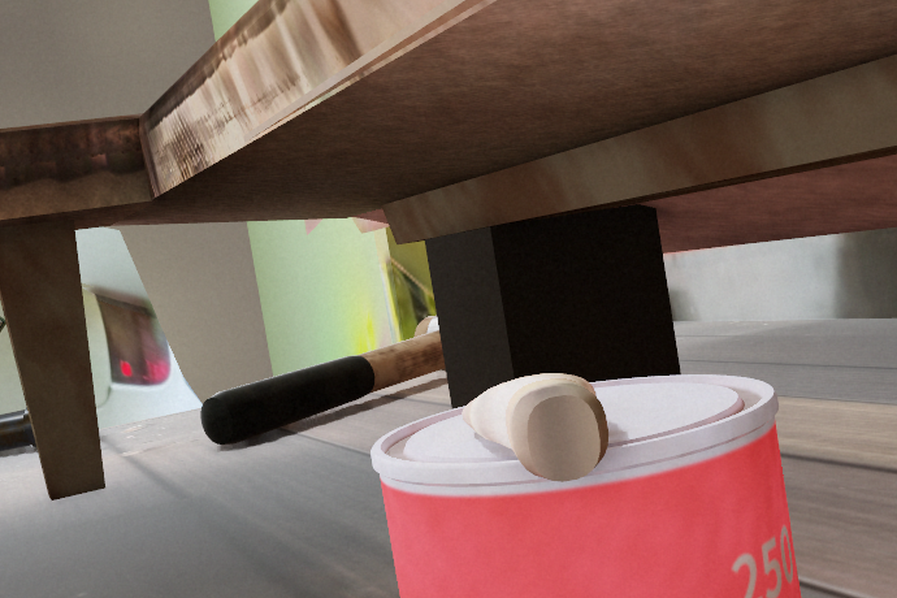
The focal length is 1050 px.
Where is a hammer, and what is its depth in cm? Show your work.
Pixel: (310, 390)
Edges: (317, 365), (332, 408)
Apparent size = √((332 − 317)² + (408 − 365)²) = 46 px
Physical size ≈ 3.1 cm
Depth = focal length × physical size ÷ apparent size = 1050 × 3.1 ÷ 46 = 70.8 cm
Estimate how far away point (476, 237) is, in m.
0.53
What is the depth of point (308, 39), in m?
0.31
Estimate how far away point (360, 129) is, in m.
0.36
